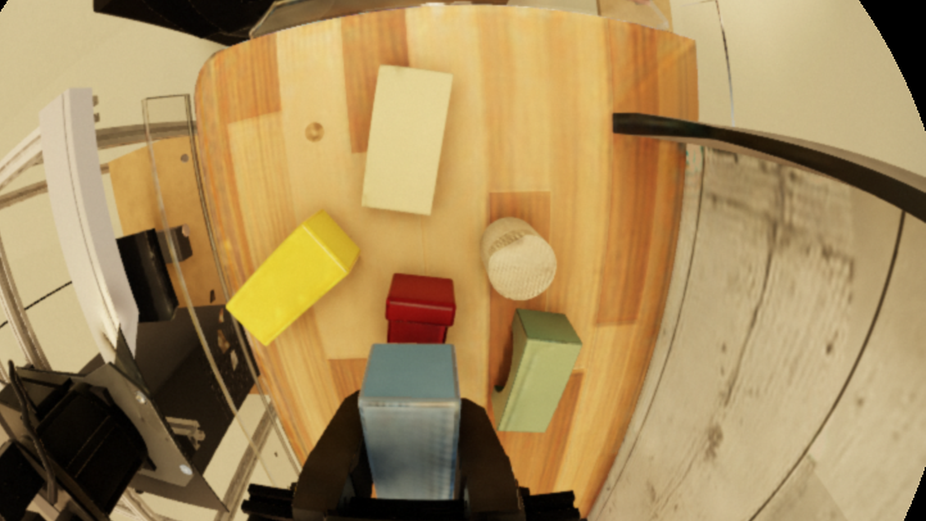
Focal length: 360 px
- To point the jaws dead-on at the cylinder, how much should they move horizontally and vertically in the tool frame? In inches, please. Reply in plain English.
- You'd go 1 inch right and 2 inches up.
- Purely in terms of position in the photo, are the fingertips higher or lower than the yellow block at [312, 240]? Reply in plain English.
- The fingertips are lower in the photo.
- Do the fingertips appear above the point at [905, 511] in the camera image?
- Yes.
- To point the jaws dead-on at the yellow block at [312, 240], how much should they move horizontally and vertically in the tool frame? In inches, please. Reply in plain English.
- You'd go 2 inches left and 2 inches up.
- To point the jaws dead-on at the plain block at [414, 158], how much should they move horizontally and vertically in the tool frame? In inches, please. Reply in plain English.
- You'd go 0 inches left and 3 inches up.
